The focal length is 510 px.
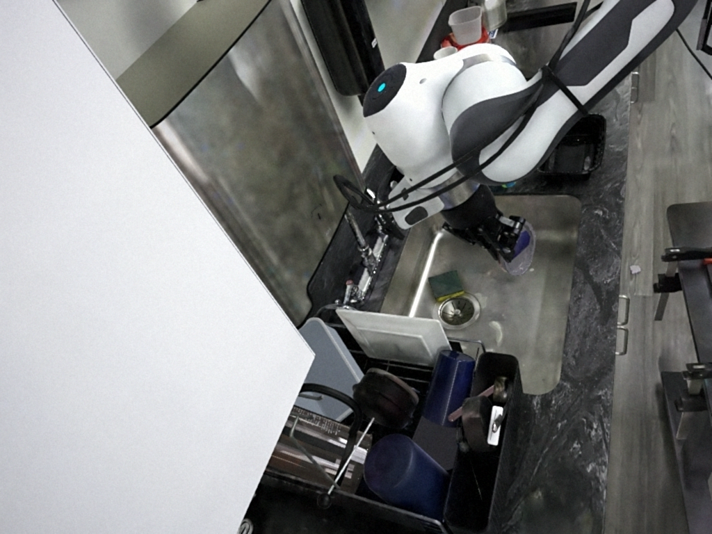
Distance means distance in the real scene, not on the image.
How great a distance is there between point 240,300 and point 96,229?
0.481 feet

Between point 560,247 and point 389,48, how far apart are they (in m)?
0.731

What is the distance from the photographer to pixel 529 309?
1.199 meters

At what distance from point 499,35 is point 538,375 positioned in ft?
4.099

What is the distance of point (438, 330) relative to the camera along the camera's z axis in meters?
0.803

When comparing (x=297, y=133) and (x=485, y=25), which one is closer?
(x=297, y=133)

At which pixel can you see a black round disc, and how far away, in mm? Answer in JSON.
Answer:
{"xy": [389, 394], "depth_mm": 762}

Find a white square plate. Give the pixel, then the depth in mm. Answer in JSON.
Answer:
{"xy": [391, 334], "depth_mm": 840}

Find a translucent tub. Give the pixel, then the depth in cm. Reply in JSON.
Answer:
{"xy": [461, 21], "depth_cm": 173.3}

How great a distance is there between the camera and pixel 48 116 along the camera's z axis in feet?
0.929

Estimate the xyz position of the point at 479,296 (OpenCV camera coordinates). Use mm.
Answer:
(308, 74, 1273)

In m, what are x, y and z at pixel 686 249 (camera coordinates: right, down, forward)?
(0.645, -0.033, 0.996)

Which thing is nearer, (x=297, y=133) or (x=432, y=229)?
(x=297, y=133)

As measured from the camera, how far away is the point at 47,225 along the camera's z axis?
28.6 cm

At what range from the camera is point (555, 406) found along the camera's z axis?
88.9 centimetres

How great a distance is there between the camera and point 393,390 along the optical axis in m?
0.767

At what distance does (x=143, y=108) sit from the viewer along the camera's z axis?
0.547 metres

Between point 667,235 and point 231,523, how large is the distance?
7.035 ft

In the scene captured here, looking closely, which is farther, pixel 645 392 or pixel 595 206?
pixel 645 392

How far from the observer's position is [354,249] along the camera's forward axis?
1.288m
